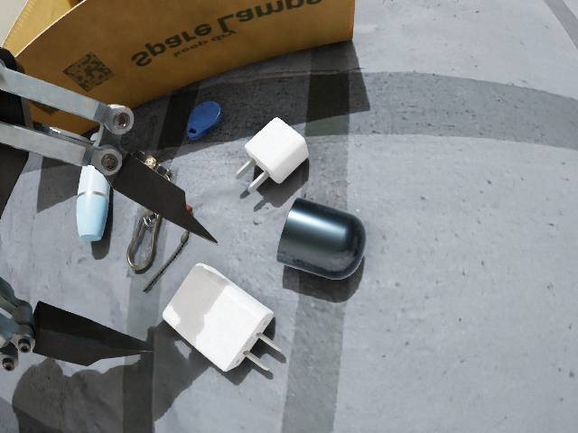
Would a 2.9 cm slot accommodate the dark glossy rounded cap widthwise?
(A) Yes (B) No

(B)

Find the real distance, not the image one, between the dark glossy rounded cap seen at x=315, y=237 and the metal keychain seen at x=144, y=215.
(A) 3 cm (B) 13 cm (C) 6 cm (D) 1 cm

(B)

Any idea how far the large white charger plug seen at x=209, y=308 is from the small white charger plug seen at x=276, y=159?
(A) 9 cm (B) 3 cm (C) 6 cm (D) 4 cm

(A)

Can you tell me whether the blue key fob or the small white charger plug seen at x=276, y=159 is closer to the camera?
(A) the blue key fob (B) the small white charger plug

(B)

